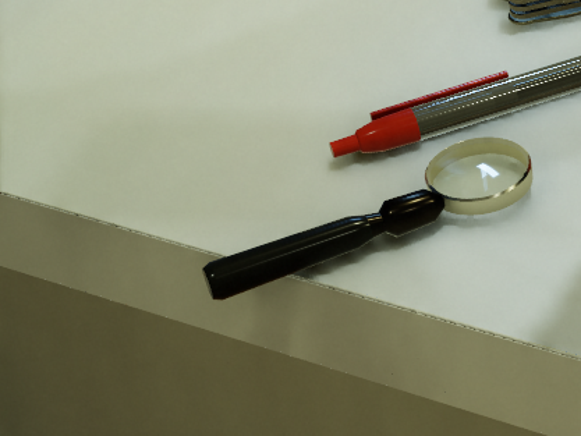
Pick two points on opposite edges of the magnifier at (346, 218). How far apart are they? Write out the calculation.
Actual size ≈ 9.8 cm
Edge pixels: (206, 264), (530, 159)
Apparent size = √((530 − 206)² + (264 − 159)²) = 341 px
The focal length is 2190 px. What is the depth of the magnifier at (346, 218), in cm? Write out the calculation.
Distance from the camera = focal length × actual size / apparent size = 2190 × 9.8 / 341 = 62.9 cm
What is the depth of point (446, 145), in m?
0.653
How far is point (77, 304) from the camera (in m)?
0.787
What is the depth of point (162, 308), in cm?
65.6
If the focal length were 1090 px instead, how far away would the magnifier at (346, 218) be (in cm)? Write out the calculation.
Distance from the camera = focal length × actual size / apparent size = 1090 × 9.8 / 341 = 31.3 cm
